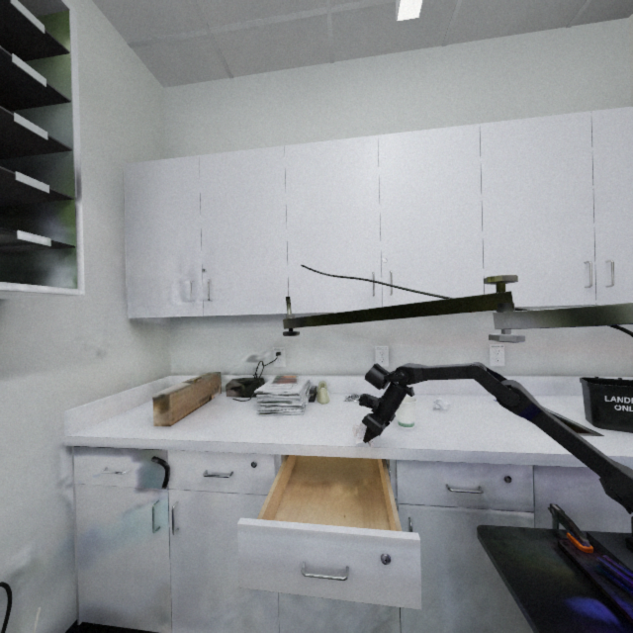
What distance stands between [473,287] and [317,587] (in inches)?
44.18

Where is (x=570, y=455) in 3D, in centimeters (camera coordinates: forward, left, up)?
(78.7, -77.1, -42.2)

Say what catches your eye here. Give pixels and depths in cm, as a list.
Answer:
- cardboard box [178,401]: 112.6 cm
- open drawer [302,533]: 60.2 cm

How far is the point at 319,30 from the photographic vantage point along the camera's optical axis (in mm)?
1322

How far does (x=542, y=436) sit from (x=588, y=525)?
258mm

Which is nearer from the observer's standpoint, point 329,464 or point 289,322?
point 289,322

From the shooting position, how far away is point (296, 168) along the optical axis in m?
1.197

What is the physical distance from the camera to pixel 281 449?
90.1 centimetres

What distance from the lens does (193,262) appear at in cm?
126.3

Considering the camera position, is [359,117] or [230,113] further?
[230,113]

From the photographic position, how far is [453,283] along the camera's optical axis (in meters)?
1.112

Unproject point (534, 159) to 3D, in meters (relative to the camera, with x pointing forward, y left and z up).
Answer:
(1.070, -0.901, 0.648)

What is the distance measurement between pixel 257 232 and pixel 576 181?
135.1 centimetres

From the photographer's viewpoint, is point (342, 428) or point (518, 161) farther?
point (518, 161)

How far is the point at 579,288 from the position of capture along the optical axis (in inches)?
41.40

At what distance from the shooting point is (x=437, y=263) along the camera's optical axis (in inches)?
44.10

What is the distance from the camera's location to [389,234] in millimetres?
1145

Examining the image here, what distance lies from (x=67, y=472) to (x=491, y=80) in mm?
2706
